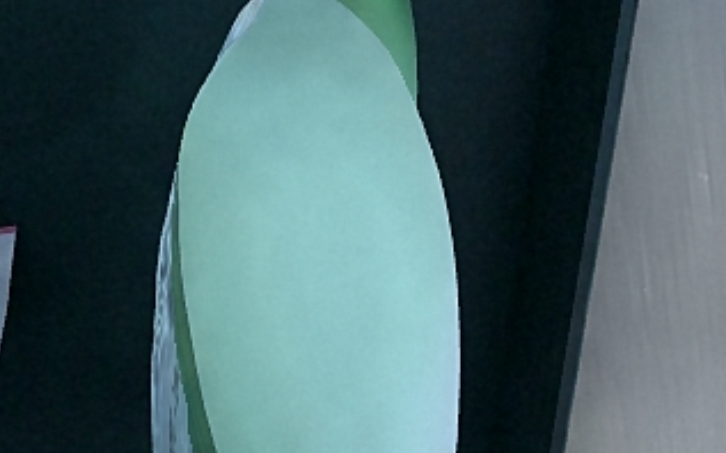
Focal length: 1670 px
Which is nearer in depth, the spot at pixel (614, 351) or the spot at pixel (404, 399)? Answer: The spot at pixel (404, 399)
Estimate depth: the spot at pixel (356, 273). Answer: ~0.171 m
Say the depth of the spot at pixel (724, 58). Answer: ~0.357 m
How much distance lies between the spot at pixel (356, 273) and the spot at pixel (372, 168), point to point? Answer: ~0.013 m
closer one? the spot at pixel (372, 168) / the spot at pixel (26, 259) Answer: The spot at pixel (372, 168)
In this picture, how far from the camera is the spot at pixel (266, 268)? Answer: ~0.154 m
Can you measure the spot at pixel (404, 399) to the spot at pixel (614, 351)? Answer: ~0.203 m
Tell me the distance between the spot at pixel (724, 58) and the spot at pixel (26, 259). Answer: ~0.156 m
